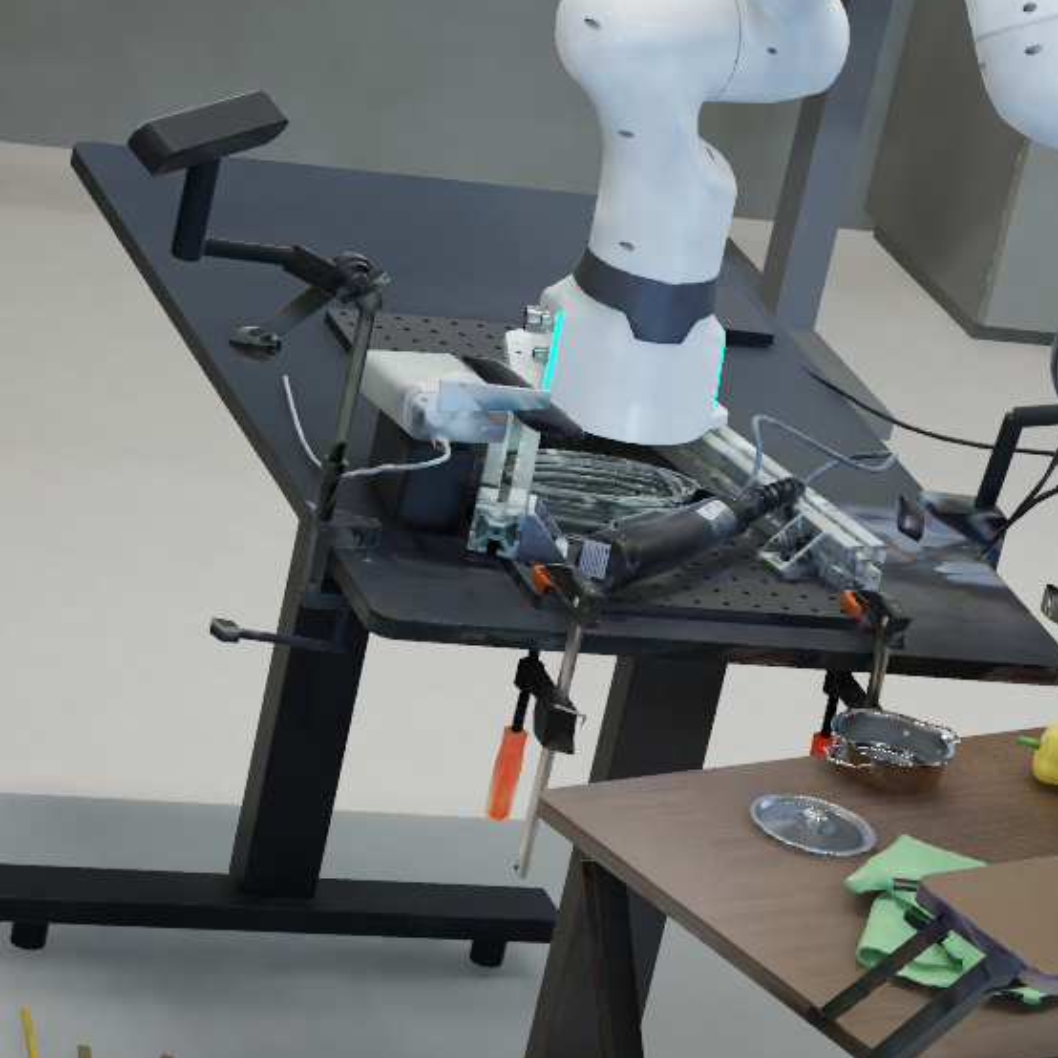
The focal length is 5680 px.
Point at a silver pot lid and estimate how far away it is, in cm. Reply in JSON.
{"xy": [785, 816], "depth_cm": 428.3}
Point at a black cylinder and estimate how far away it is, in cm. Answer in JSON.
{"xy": [715, 522], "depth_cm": 454.1}
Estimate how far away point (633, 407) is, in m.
4.663
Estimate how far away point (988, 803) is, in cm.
441.1
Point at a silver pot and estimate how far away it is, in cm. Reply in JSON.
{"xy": [864, 743], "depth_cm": 444.5}
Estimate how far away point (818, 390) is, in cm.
506.2
